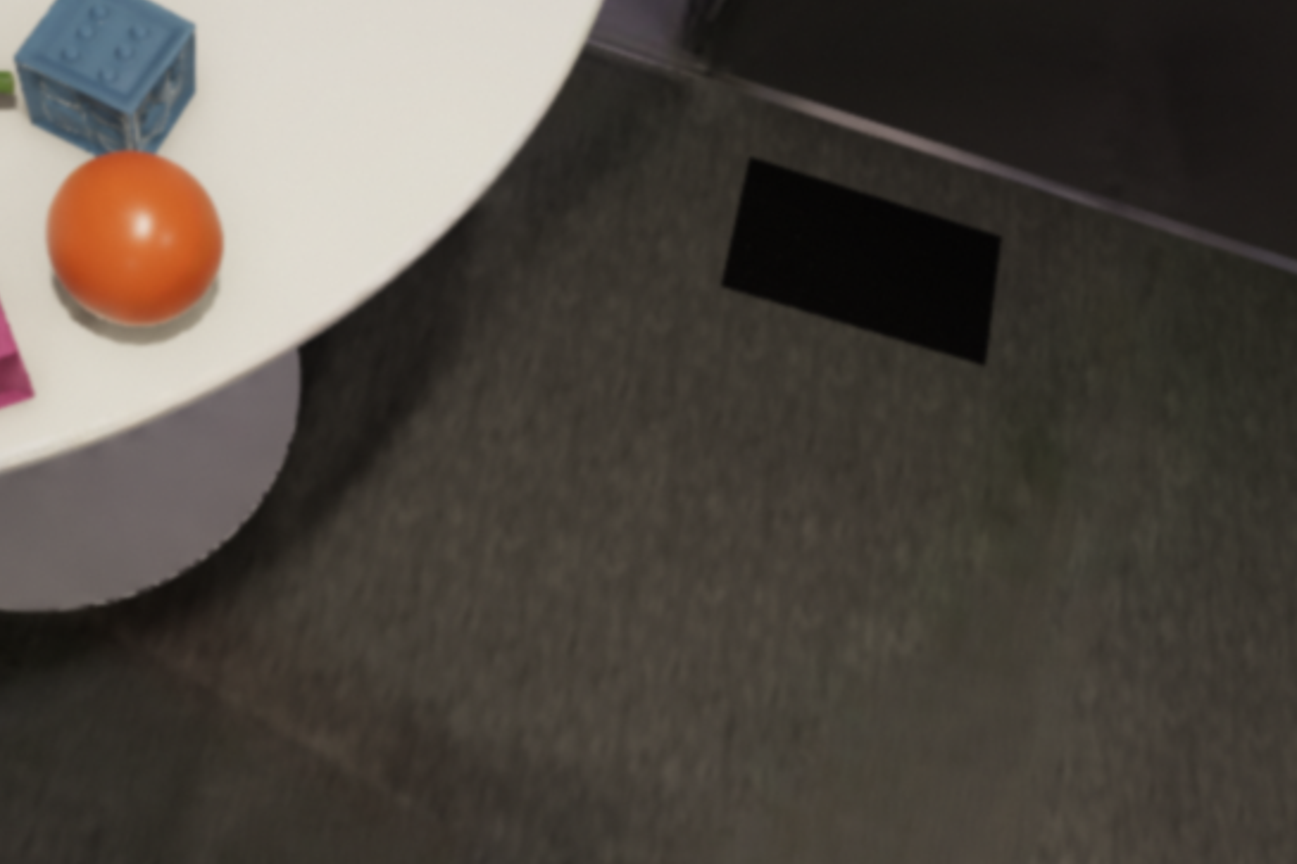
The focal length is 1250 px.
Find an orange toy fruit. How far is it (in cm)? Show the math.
Pixel: (124, 213)
Edge pixels: (45, 238), (223, 238)
Span in pixels = 223 - 45 = 178 px
Actual span ≈ 6.9 cm
Depth = focal length · actual span / span in pixels = 1250 · 6.9 / 178 = 48.5 cm
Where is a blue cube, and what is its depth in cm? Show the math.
Pixel: (70, 77)
Edge pixels: (31, 32), (185, 109)
Span in pixels = √((185 - 31)² + (109 - 32)²) = 172 px
Actual span ≈ 7.7 cm
Depth = focal length · actual span / span in pixels = 1250 · 7.7 / 172 = 56.0 cm
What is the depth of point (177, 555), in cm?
155.4
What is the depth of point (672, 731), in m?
1.636
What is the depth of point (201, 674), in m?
1.526
